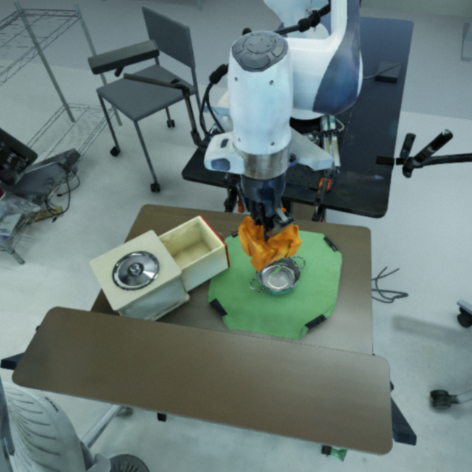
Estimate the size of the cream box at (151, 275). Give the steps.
Real size ≈ 27.3 cm
Opposite edges: (107, 298), (224, 238)
Apparent size = sqrt((224 - 107)^2 + (298 - 238)^2) = 131 px
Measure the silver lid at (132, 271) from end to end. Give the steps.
Real size ≈ 9.8 cm
Opposite edges: (113, 281), (157, 259)
Apparent size = sqrt((157 - 113)^2 + (281 - 259)^2) = 49 px
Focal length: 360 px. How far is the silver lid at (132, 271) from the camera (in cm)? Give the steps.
Depth = focal length * real size / apparent size = 360 * 9.8 / 49 = 72.0 cm
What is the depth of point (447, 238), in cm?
181.5
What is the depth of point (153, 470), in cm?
124.7
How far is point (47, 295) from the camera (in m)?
1.70
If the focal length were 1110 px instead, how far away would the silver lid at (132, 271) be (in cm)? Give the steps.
Depth = focal length * real size / apparent size = 1110 * 9.8 / 49 = 222.0 cm
